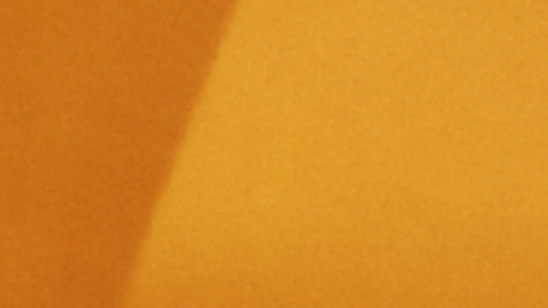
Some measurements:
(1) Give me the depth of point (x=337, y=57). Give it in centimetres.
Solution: Somewhere near 14.2 cm.
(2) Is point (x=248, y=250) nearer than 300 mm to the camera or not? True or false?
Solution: true
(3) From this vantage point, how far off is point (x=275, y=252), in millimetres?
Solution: I'd estimate 132 mm.
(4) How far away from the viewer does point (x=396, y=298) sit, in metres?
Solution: 0.130 m, roughly.
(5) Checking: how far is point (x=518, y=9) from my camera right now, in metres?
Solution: Roughly 0.145 m from the viewpoint.
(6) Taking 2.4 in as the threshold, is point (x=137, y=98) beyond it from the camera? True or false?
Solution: true
